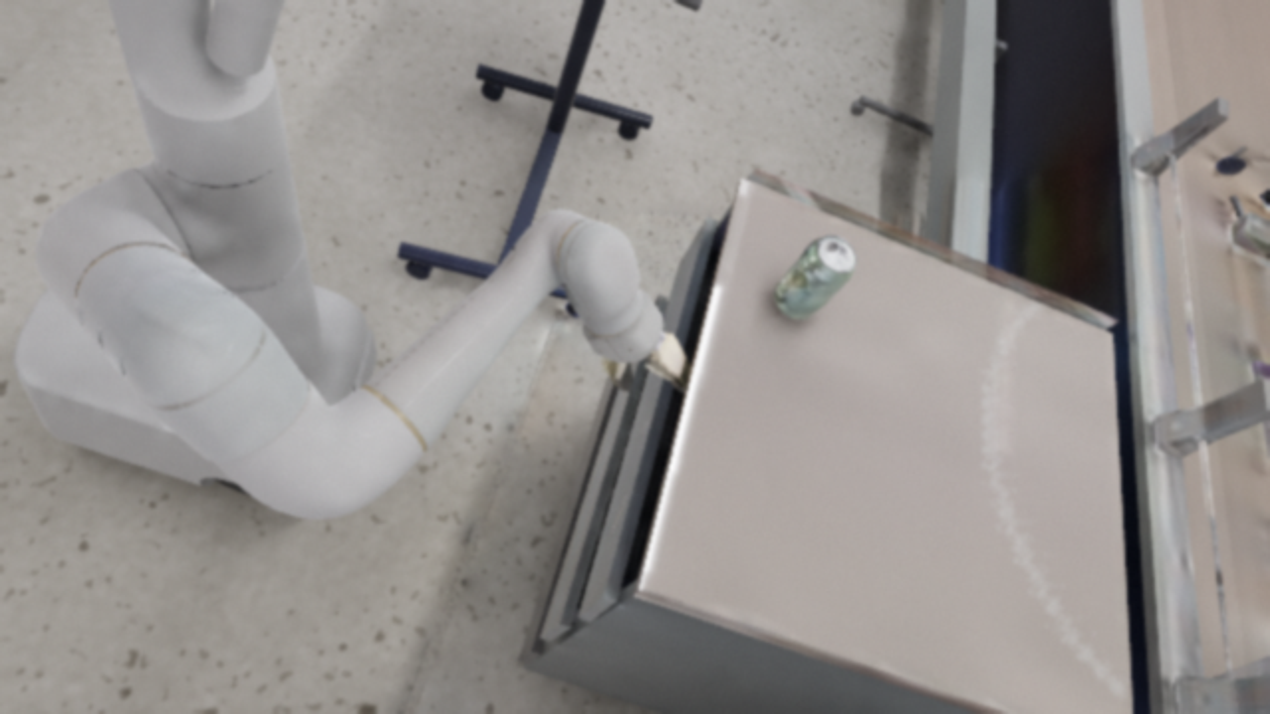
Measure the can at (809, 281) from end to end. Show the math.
True size ≈ 12.8 cm
Endpoints: (780, 311), (849, 242)
Apparent size = √((849 − 780)² + (311 − 242)²) = 98 px
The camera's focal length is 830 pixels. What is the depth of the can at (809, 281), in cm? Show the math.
Depth = focal length × true size ÷ apparent size = 830 × 12.8 ÷ 98 = 108.4 cm
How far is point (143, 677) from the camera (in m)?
1.442
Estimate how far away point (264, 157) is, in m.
0.906
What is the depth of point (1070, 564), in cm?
107.0
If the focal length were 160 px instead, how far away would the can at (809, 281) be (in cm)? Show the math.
Depth = focal length × true size ÷ apparent size = 160 × 12.8 ÷ 98 = 20.9 cm
